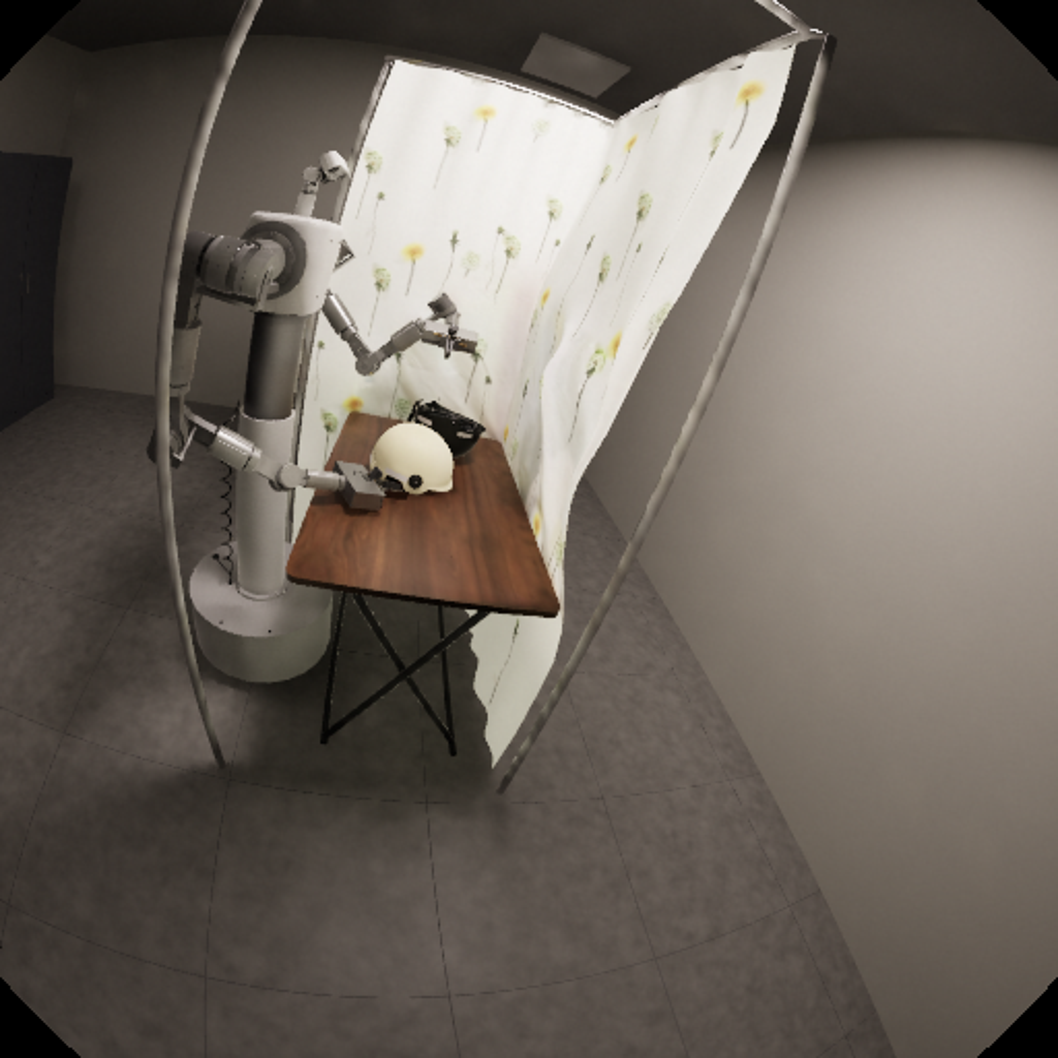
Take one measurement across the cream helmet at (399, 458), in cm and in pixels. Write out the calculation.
Real size ≈ 23.4 cm
Edges: (370, 458), (452, 458)
Apparent size = 452 - 370 = 82 px
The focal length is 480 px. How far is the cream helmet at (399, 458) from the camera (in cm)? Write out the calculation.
Distance = focal length · real size / apparent size = 480 · 23.4 / 82 = 137.0 cm
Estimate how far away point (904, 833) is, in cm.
100.1
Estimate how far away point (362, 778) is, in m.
1.25
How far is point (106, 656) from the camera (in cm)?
116.3
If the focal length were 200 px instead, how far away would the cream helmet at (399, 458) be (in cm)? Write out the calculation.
Distance = focal length · real size / apparent size = 200 · 23.4 / 82 = 57.1 cm
